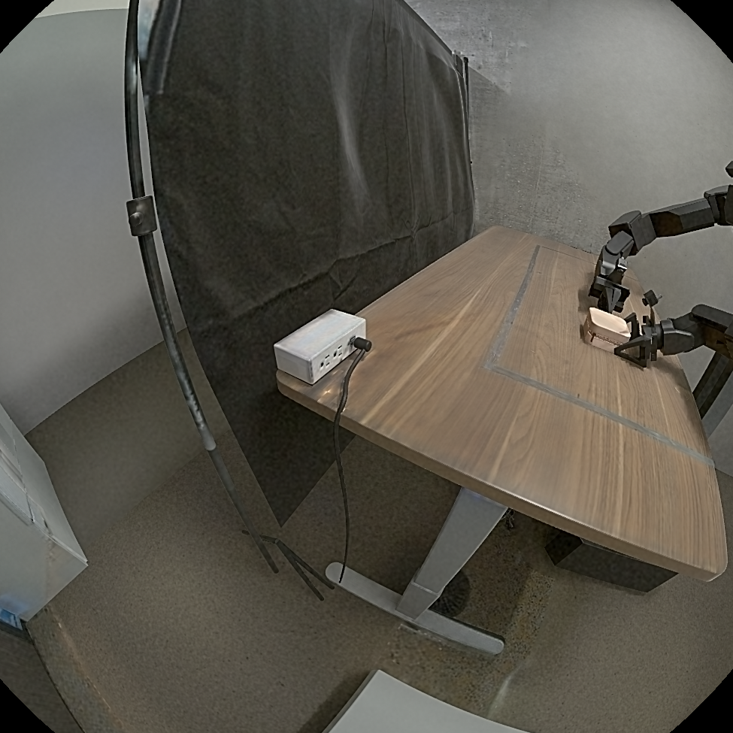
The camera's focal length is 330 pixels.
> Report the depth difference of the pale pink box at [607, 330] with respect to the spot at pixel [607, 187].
-52.2 centimeters
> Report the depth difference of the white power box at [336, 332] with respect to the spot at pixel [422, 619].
-33.8 centimeters
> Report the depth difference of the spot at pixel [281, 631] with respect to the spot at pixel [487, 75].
-27.0 centimeters
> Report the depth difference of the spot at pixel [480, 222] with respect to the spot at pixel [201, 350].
109.7 centimeters
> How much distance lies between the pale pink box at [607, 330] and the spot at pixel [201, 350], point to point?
74.0 centimeters
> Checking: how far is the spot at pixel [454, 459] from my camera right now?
36.4 centimeters
